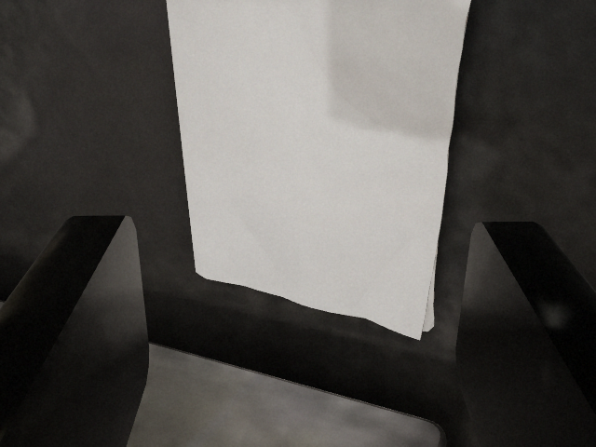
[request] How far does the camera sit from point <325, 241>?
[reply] 17.1cm.
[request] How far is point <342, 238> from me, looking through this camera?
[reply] 16.8cm.
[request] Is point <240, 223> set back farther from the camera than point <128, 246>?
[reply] Yes.
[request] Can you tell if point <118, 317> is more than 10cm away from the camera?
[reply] No.
